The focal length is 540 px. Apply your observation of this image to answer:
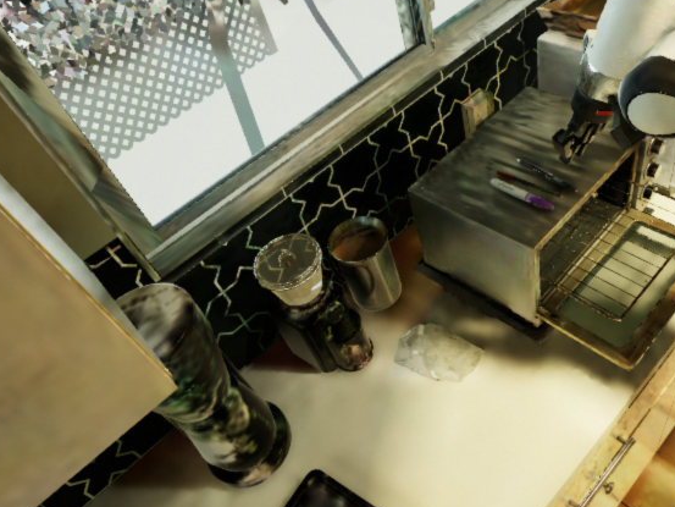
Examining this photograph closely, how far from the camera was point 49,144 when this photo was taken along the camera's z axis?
771 millimetres

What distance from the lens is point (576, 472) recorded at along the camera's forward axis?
889mm

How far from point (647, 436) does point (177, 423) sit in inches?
44.13

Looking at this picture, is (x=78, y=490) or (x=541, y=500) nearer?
(x=541, y=500)

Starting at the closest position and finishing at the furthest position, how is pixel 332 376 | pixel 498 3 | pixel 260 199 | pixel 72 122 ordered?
pixel 72 122, pixel 260 199, pixel 332 376, pixel 498 3

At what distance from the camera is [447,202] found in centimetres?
101.9

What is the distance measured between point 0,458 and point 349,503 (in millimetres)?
572

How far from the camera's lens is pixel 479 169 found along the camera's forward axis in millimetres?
1057

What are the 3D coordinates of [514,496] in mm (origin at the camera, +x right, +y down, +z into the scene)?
(294, 403, 873)

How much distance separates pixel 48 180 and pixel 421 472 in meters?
0.758

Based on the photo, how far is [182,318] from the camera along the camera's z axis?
77.3 centimetres

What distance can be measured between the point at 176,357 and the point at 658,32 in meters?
0.752

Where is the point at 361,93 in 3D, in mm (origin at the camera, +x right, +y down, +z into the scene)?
(54, -347, 1163)

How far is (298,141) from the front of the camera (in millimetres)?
1112

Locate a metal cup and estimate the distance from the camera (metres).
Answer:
[381,280], 1.143 metres

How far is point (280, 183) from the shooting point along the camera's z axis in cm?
106.8

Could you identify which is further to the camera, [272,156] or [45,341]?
[272,156]

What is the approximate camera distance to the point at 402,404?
3.421 ft
